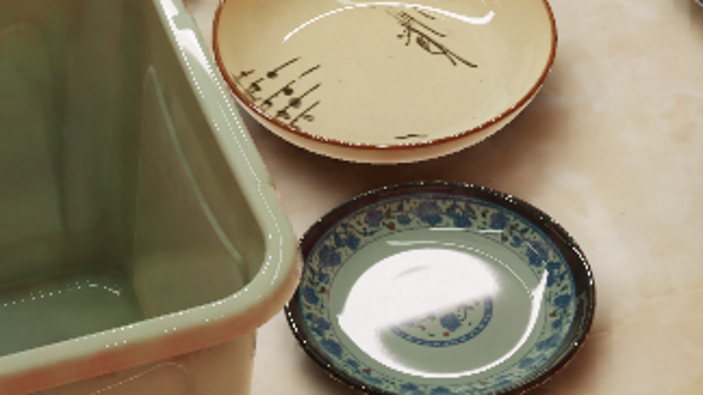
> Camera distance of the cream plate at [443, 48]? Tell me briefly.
Depth: 1.85 m.
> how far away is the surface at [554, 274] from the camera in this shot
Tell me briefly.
Maybe 1.73 m.
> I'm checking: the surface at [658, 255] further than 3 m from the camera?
no
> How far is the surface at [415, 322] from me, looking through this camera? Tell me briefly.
Around 1.71 m.
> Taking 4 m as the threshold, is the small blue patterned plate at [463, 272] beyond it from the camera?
no
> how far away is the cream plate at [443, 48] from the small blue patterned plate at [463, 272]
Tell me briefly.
approx 0.16 m
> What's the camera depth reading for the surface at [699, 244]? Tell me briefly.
Approximately 1.76 m.
